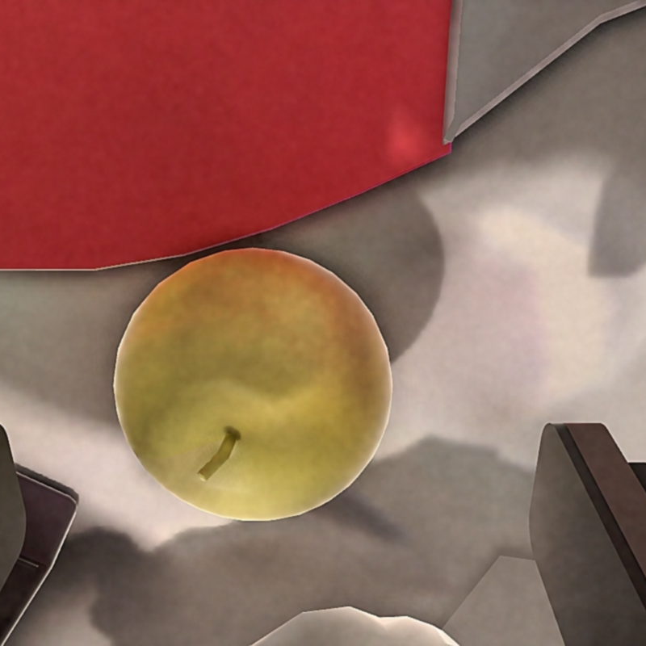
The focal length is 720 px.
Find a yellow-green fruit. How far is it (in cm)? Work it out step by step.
Position in the image: (236, 418)
Opposite edges: (115, 369), (390, 400)
Size in pixels = √((390 − 115)² + (400 − 369)²) = 277 px
Real size ≈ 4.4 cm
Depth = focal length × real size / size in pixels = 720 × 4.4 / 277 = 11.4 cm
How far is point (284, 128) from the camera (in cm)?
12.5
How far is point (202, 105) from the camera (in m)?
0.123
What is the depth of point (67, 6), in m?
0.116
